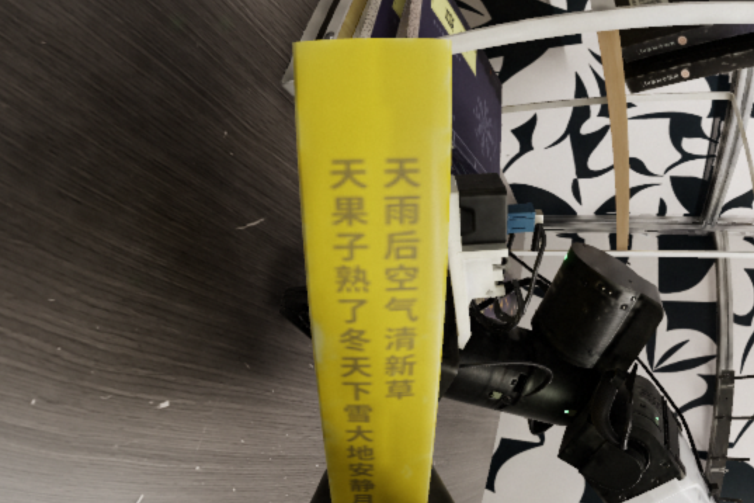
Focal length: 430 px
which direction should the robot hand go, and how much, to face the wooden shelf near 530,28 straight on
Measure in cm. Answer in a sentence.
Along its own axes, the gripper should go toward the wooden shelf near 530,28 by 7.6 cm right and 11.4 cm up.
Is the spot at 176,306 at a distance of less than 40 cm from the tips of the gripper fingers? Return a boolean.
true
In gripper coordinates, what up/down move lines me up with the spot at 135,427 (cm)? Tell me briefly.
Shift 6.8 cm down.
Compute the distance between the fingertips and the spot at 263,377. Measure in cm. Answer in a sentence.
From the end effector fingertips to the spot at 263,377 it is 18.4 cm.
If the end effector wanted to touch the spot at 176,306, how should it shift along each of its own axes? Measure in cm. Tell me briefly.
It's 10.3 cm left, 2.3 cm down and 11.7 cm forward.
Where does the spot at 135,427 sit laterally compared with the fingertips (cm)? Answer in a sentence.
For the fingers to line up with the spot at 135,427, the hand should shift 12.1 cm left.
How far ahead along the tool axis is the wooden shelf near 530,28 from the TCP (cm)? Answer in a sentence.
The approach depth from the fingertips to the wooden shelf near 530,28 is about 14.1 cm.
